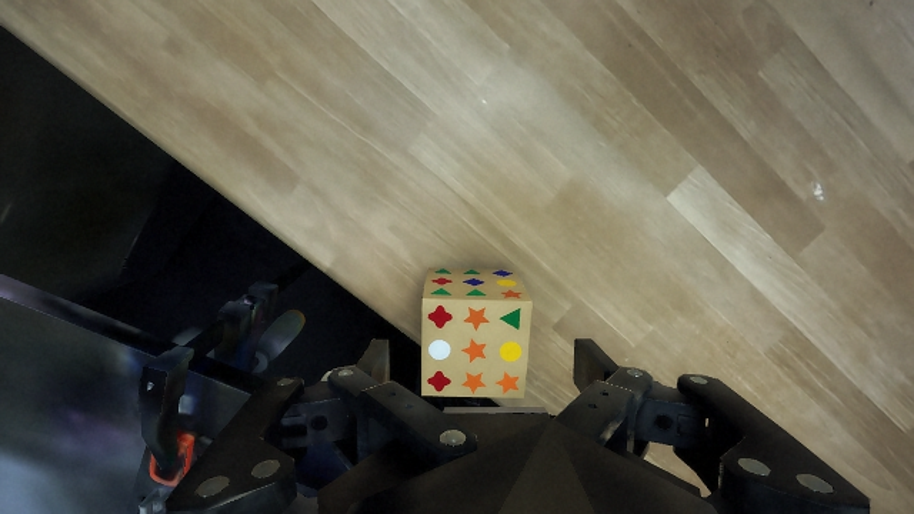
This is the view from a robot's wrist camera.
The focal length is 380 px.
**Question:** From the tips of the fingers, how far forward along the approach axis is pixel (891,493)?
**Answer:** 3.3 inches

**Question:** gripper pushed 1 inch where it points... still short of pixel (233,36)? (yes/no)
**Answer:** yes

**Question:** Across and up/down, how far is pixel (233,36) from where the TCP is pointing?
**Answer:** 5.4 inches left, then 6.5 inches up

**Question:** Fingertips: closer than 0.38 inches to the patterned cube @ (460,314)? (yes/no)
**Answer:** no

**Question:** From this vantage point, how far off is pixel (666,103)?
**Answer:** 8.7 inches

**Question:** Must the end effector translate rightward to align with pixel (666,103)? (yes/no)
**Answer:** yes

**Question:** How far across, left or right, is pixel (891,493) from the jaws?
**Answer:** 12.6 inches right

